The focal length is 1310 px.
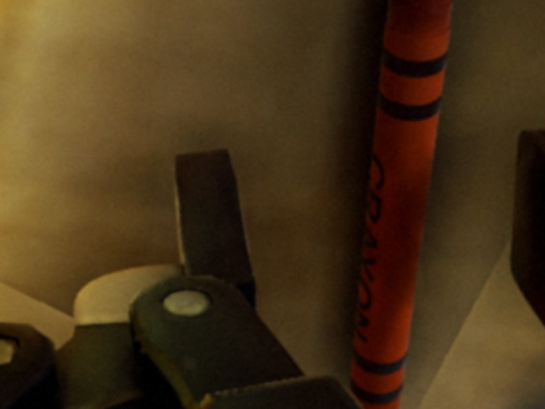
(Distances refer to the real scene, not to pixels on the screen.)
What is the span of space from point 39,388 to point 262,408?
0.024 metres

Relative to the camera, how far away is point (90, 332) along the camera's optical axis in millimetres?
129

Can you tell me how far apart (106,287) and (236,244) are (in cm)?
1.5

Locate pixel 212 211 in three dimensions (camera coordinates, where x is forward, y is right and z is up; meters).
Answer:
(0.148, -0.007, -0.001)

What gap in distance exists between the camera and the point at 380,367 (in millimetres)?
194

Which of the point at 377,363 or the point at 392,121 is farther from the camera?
the point at 377,363

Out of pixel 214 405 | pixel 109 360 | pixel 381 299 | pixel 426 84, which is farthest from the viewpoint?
pixel 381 299

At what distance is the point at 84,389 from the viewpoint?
12.0 cm

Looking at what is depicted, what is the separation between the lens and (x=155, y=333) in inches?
4.60

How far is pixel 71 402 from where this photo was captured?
0.118m

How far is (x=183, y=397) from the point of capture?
108 mm

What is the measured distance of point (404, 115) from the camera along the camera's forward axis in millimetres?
165

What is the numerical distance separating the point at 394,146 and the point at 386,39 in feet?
0.049

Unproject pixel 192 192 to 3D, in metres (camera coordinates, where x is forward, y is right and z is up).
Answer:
(0.152, -0.009, 0.001)

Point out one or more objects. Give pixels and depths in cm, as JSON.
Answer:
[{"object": "red crayon", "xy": [392, 242], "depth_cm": 17.8}]

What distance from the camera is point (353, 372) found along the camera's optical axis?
19.8cm

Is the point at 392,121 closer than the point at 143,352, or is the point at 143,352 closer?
the point at 143,352

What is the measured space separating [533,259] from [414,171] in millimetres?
19
